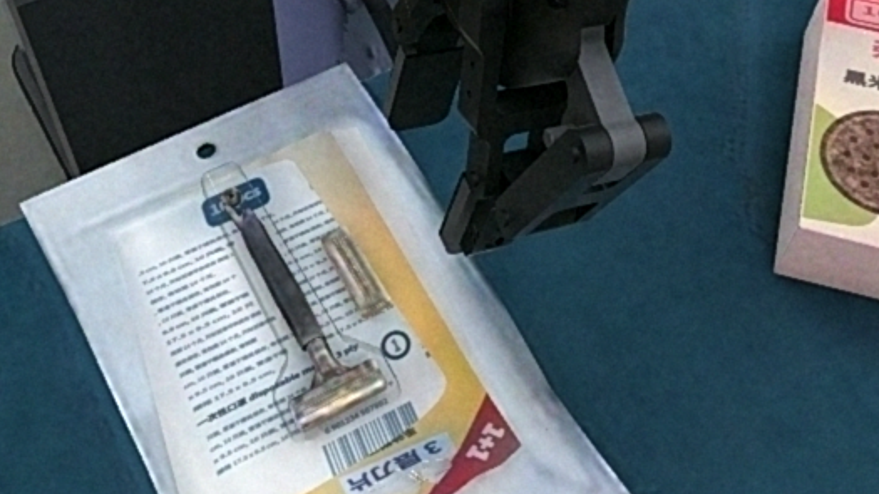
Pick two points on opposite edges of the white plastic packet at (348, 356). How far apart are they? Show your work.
True size ≈ 16.5 cm
Opposite edges: (138, 452), (495, 289)
Size in the image = √((495 - 138)² + (452 - 289)²) = 392 px
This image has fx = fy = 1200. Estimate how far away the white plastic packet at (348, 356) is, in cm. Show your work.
Depth = focal length × true size / size in the image = 1200 × 16.5 / 392 = 50.5 cm
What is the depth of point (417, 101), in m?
0.397
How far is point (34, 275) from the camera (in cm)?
53.5
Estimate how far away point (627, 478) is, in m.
0.492
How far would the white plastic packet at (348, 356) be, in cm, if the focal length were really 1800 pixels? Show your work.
Depth = focal length × true size / size in the image = 1800 × 16.5 / 392 = 75.8 cm
